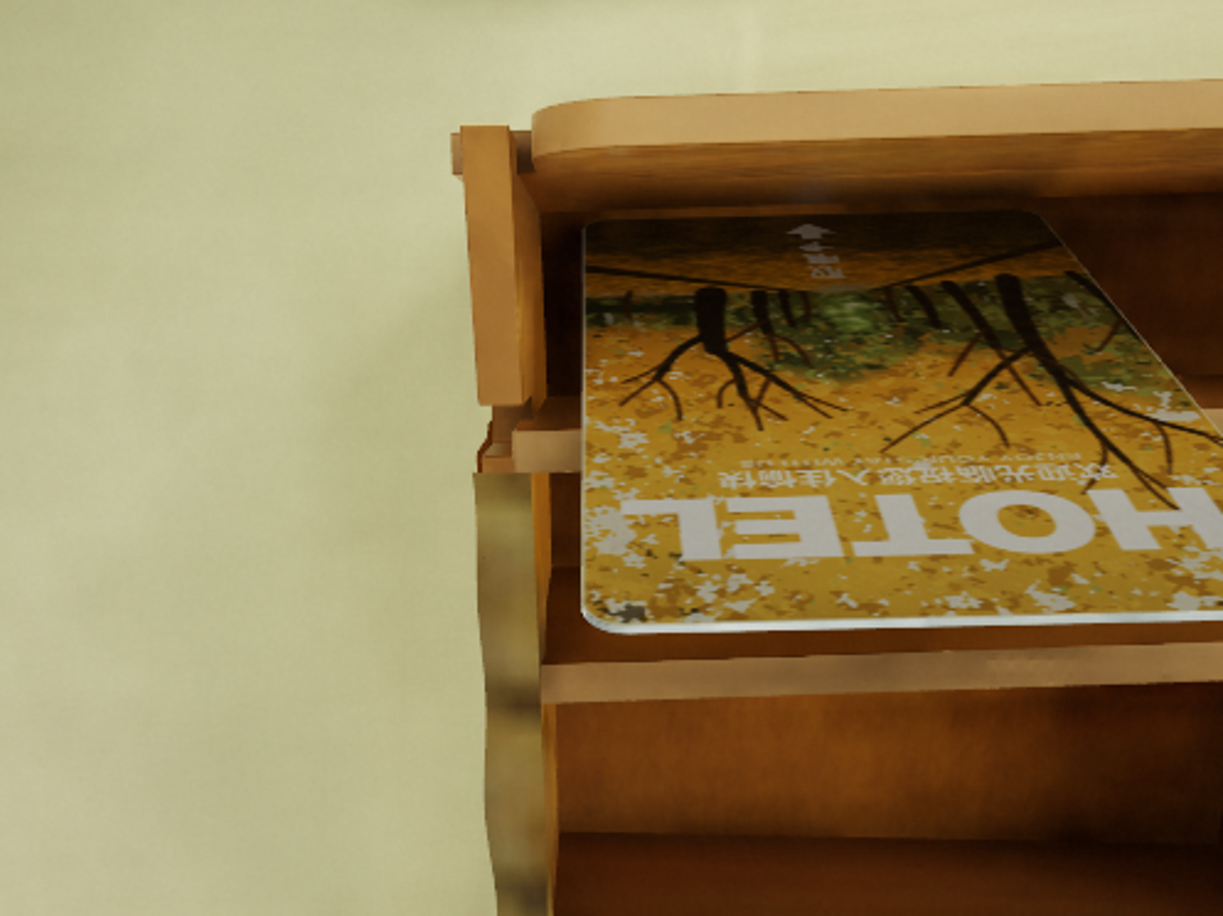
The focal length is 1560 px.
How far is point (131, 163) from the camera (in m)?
0.26
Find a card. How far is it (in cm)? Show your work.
Pixel: (941, 363)
Endpoints: (583, 426), (1202, 412)
Apparent span = √((1202 - 583)² + (426 - 412)²) = 619 px
Real span ≈ 5.4 cm
Depth = focal length × real span / apparent span = 1560 × 5.4 / 619 = 13.6 cm
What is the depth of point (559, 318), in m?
0.19
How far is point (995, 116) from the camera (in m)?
0.12
